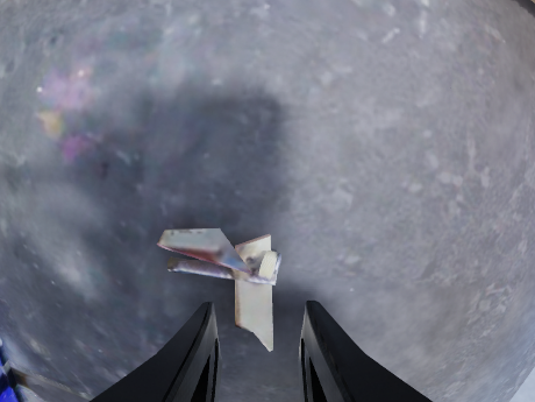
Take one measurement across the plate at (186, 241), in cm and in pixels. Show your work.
True size ≈ 1.0 cm
Edge pixels: (203, 260), (213, 228)
Size in the image = √((213 - 203)² + (260 - 228)²) = 34 px
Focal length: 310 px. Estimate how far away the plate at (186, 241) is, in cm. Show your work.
Depth = focal length · true size / size in the image = 310 · 1.0 / 34 = 9.1 cm
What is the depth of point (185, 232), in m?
0.092
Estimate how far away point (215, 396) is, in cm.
8.0
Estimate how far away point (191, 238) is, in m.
0.091
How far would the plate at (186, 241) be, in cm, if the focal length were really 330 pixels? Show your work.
Depth = focal length · true size / size in the image = 330 · 1.0 / 34 = 9.7 cm
